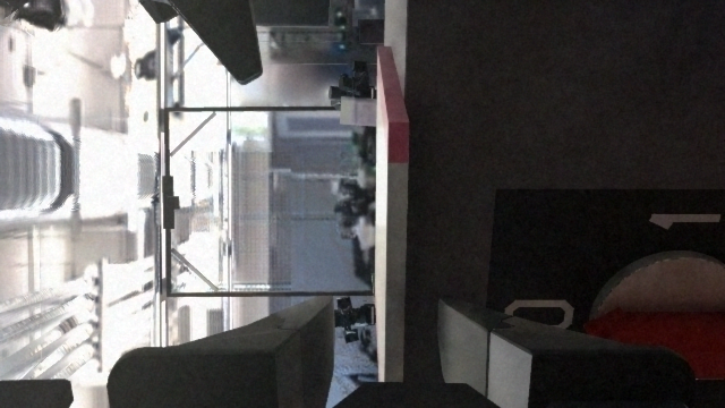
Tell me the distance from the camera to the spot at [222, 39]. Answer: around 0.318 metres
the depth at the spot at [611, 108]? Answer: around 0.207 metres
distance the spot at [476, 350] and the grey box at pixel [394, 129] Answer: around 0.056 metres
